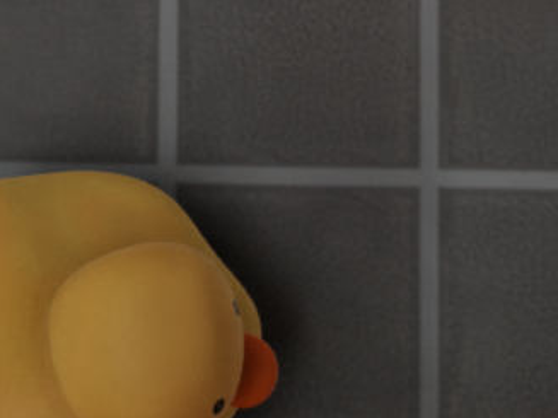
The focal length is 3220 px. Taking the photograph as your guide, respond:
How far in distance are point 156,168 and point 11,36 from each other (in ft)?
0.10

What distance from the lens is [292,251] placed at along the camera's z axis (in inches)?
18.70

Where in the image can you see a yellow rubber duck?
(96, 386)

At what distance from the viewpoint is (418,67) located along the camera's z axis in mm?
479

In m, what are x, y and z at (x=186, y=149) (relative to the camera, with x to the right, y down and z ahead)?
(-0.014, -0.009, 0.475)

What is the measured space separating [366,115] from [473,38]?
2.0 centimetres

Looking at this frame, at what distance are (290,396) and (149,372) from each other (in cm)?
4.8

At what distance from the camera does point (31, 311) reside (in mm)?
447

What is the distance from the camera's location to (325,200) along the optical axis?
47.6 centimetres

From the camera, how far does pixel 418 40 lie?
47.9 centimetres

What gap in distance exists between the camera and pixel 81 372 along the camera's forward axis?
1.423 ft

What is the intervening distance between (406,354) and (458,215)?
0.072 ft

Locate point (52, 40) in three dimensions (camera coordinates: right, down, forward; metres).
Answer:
(-0.034, -0.025, 0.476)

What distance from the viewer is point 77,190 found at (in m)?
0.46

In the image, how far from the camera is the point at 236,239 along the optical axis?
1.556 ft
